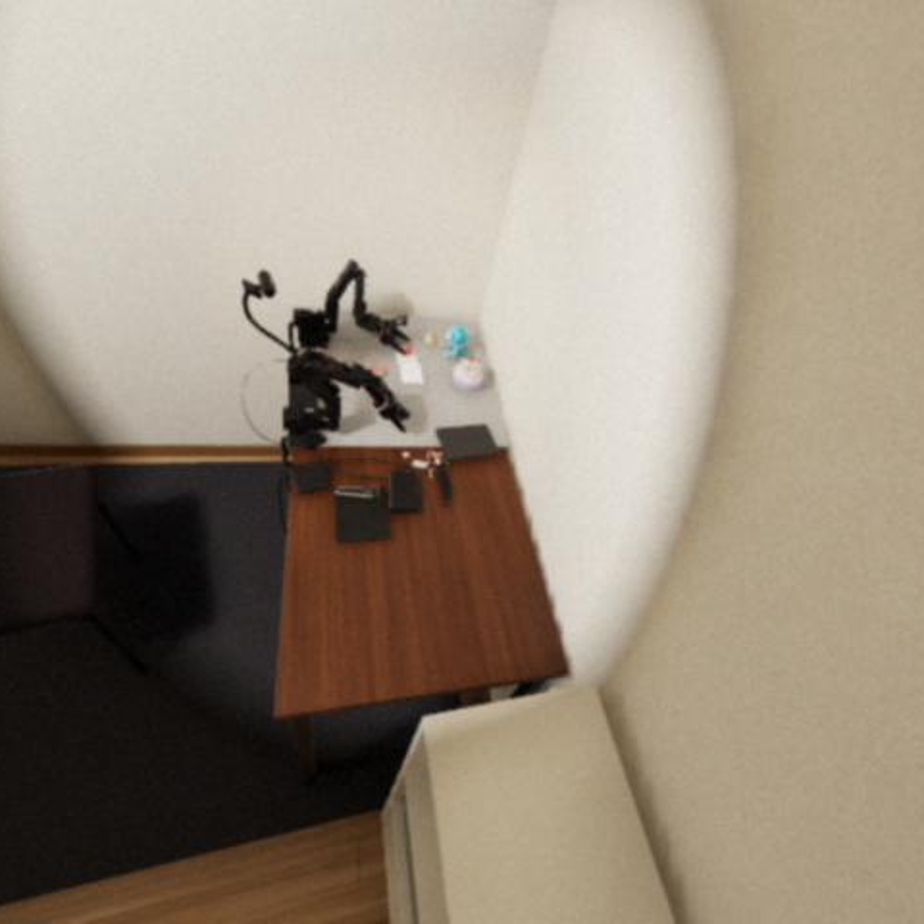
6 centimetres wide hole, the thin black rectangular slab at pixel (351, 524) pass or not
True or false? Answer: False
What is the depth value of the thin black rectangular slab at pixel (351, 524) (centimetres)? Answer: Around 111.4 centimetres
